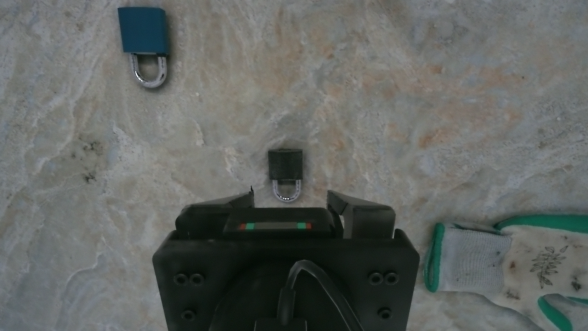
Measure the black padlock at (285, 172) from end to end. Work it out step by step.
Real size ≈ 5.1 cm
Edge pixels: (285, 148), (285, 201)
Size in the image = 201 - 148 = 53 px
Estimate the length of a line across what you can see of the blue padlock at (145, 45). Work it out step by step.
Real size ≈ 3.8 cm
Edge pixels: (123, 48), (168, 44)
Size in the image = √((168 - 123)² + (48 - 44)²) = 45 px
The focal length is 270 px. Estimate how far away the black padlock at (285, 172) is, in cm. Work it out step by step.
Distance from the camera = focal length × real size / size in the image = 270 × 5.1 / 53 = 26.0 cm
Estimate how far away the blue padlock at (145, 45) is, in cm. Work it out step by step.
Distance from the camera = focal length × real size / size in the image = 270 × 3.8 / 45 = 22.8 cm
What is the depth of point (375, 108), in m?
0.24
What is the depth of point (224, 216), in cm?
12.2
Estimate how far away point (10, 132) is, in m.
0.27
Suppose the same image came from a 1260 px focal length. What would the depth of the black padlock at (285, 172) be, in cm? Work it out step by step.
Distance from the camera = focal length × real size / size in the image = 1260 × 5.1 / 53 = 121.2 cm
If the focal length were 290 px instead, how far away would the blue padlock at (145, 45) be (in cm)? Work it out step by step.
Distance from the camera = focal length × real size / size in the image = 290 × 3.8 / 45 = 24.5 cm
